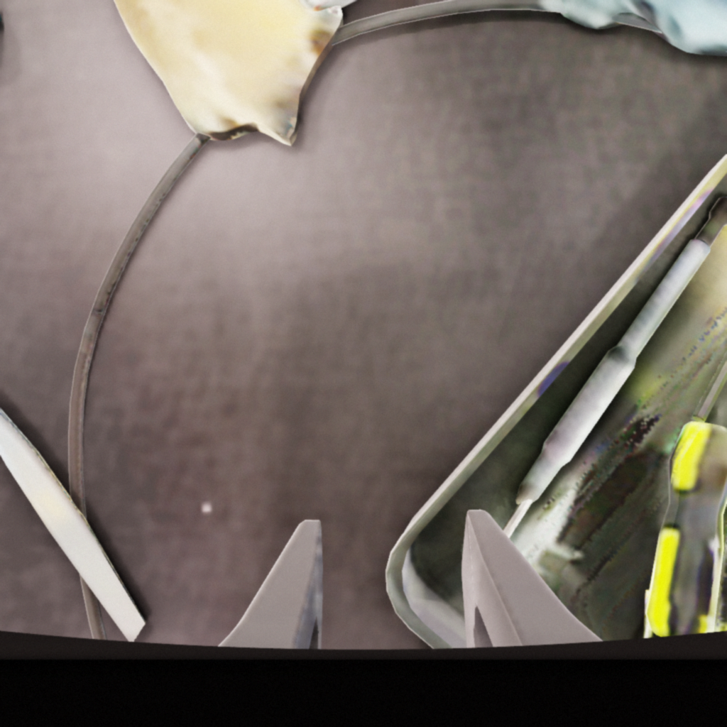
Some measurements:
### Give the horizontal offset in the image from the fingertips to the spot at (505,346). Tell me briefly.
Something like 0.033 m to the right.

### Give the horizontal offset in the image from the fingertips to the spot at (99,23). Tell me briefly.
Something like 0.079 m to the left.

### Give the horizontal offset in the image from the fingertips to the yellow black screwdriver at pixel (674,574). Tell me briefly.
Something like 0.069 m to the right.

### Give the horizontal offset in the image from the fingertips to the grey precision screwdriver at pixel (587,409). Tell me briefly.
Something like 0.052 m to the right.

### Give the horizontal offset in the image from the fingertips to the spot at (40,56). Tell me briefly.
Something like 0.095 m to the left.

### Tell me the distance from the viewpoint to the grey precision screwdriver at pixel (587,409). Tell me briefly.
0.205 m, roughly.

